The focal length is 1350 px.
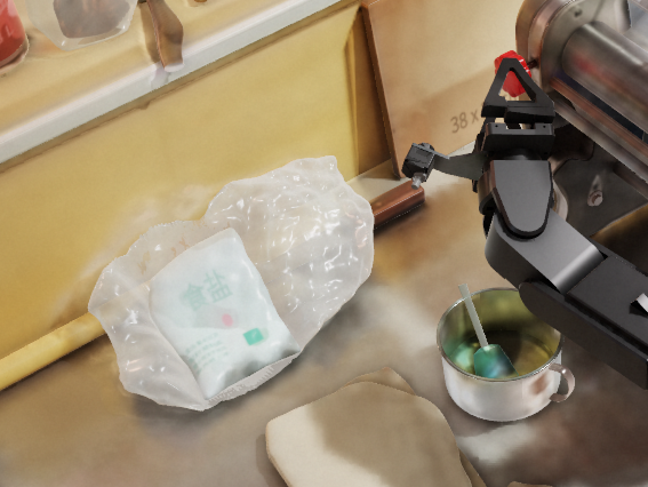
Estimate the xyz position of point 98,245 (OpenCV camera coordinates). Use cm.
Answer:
(-26.1, 0.2, 156.8)

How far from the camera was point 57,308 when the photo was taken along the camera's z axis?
5.203ft

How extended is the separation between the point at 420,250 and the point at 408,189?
0.091 metres

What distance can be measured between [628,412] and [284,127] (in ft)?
1.732

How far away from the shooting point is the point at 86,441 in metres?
1.478

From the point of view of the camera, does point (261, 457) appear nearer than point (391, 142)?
Yes

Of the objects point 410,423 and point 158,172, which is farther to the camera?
point 158,172

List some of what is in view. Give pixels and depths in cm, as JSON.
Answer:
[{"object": "long wooden rolling pin", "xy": [41, 353], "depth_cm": 154.8}, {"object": "clear plastic bag", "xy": [320, 236], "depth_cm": 156.1}]

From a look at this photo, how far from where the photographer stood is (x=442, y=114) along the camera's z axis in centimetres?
170.9

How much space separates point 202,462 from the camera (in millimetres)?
1437

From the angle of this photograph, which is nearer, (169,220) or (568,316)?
(568,316)

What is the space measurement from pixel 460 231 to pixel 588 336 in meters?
0.467

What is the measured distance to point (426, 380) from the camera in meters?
1.479

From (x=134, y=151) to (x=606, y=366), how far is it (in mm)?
572

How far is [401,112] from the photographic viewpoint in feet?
5.485

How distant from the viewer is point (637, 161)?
4.335 ft

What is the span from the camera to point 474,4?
1.654m

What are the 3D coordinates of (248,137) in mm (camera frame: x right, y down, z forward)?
(-89, -125, 1604)
